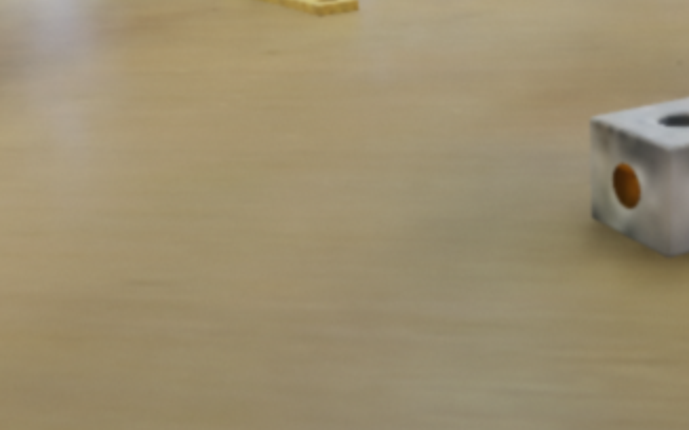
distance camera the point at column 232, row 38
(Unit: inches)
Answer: The z-distance from the camera to the point at column 232, row 38 is 20.1 inches.
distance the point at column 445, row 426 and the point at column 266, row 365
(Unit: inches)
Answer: The distance from the point at column 445, row 426 to the point at column 266, row 365 is 1.6 inches.
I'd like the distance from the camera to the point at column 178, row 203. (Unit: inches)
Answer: The distance between the lens and the point at column 178, row 203 is 11.2 inches.
